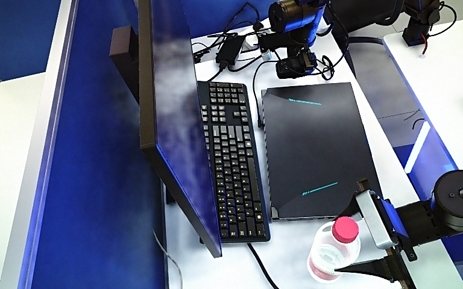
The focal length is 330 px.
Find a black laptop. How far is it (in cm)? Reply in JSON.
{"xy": [316, 136], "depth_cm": 76.7}
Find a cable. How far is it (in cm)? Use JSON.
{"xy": [236, 14], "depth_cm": 107.8}
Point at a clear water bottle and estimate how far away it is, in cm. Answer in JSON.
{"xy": [337, 254], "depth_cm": 45.2}
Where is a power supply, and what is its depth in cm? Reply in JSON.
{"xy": [233, 49], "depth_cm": 97.6}
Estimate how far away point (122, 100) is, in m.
0.699
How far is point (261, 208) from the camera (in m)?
0.709
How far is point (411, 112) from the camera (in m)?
1.737
